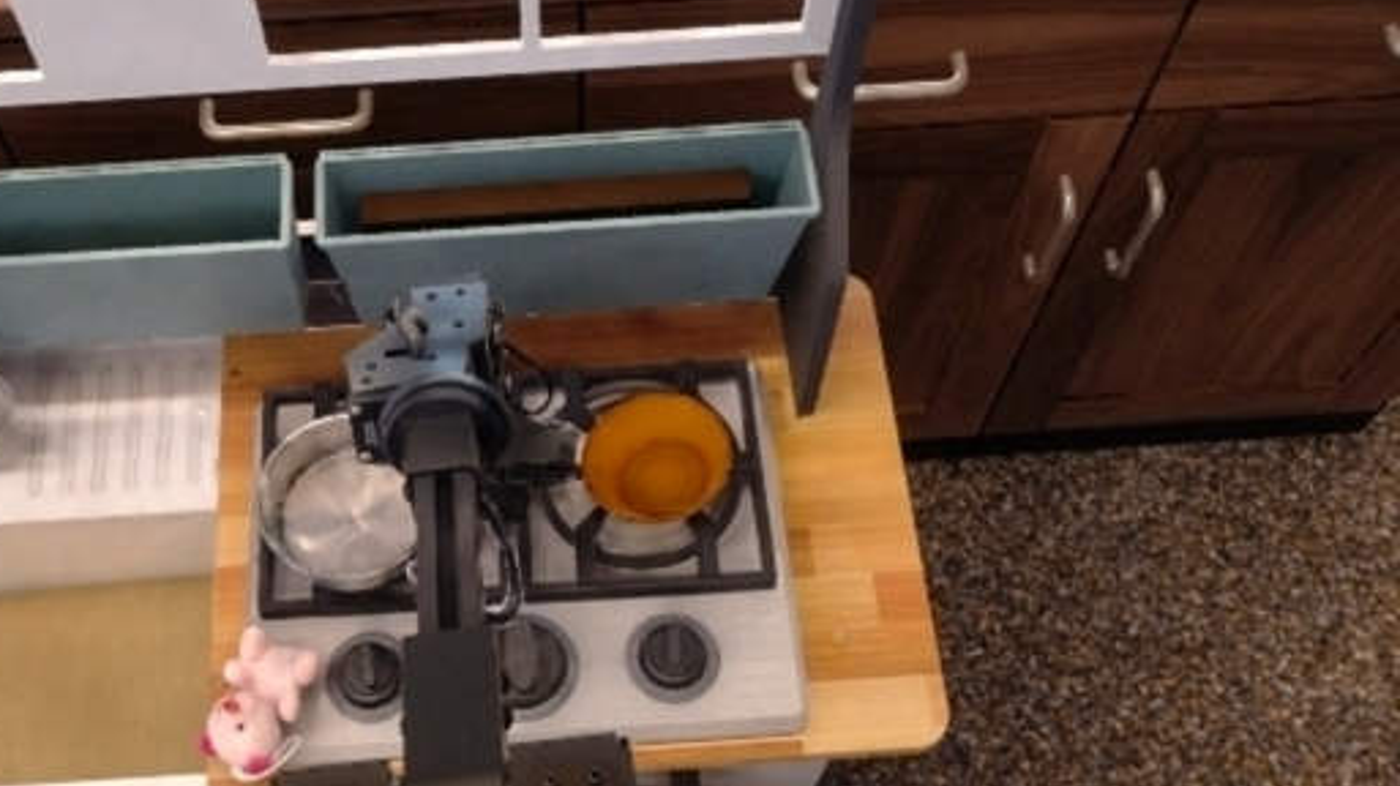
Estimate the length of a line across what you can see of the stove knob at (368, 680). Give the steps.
Actual span ≈ 3.4 cm
Opposite edges: (368, 642), (368, 708)
Span in pixels = 708 − 642 = 66 px
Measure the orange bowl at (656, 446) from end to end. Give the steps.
Actual span ≈ 8.0 cm
Opposite edges: (581, 458), (731, 458)
Span in pixels = 731 − 581 = 150 px
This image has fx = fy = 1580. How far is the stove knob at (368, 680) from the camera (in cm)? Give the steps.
Depth = focal length × actual span ÷ span in pixels = 1580 × 3.4 ÷ 66 = 81.4 cm
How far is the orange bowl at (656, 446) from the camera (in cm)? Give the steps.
Depth = focal length × actual span ÷ span in pixels = 1580 × 8.0 ÷ 150 = 84.3 cm
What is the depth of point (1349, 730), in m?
1.347
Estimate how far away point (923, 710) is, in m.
0.821
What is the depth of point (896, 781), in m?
1.337
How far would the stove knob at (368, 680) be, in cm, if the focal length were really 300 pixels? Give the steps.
Depth = focal length × actual span ÷ span in pixels = 300 × 3.4 ÷ 66 = 15.5 cm
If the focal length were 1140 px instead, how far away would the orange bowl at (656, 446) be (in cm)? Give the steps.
Depth = focal length × actual span ÷ span in pixels = 1140 × 8.0 ÷ 150 = 60.8 cm
